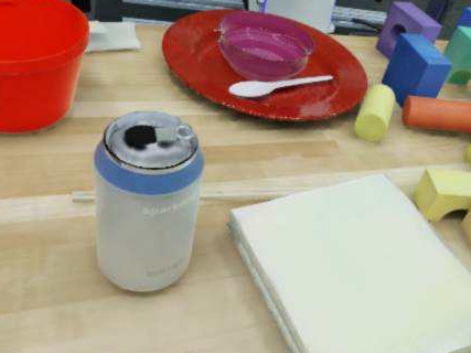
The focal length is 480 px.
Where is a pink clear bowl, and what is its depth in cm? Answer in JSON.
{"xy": [252, 44], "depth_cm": 64.3}
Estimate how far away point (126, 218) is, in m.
0.29
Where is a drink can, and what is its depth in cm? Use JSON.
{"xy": [163, 188], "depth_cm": 27.9}
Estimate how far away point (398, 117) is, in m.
0.61
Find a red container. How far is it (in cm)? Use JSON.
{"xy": [27, 72], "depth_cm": 37.9}
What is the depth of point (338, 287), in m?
0.35
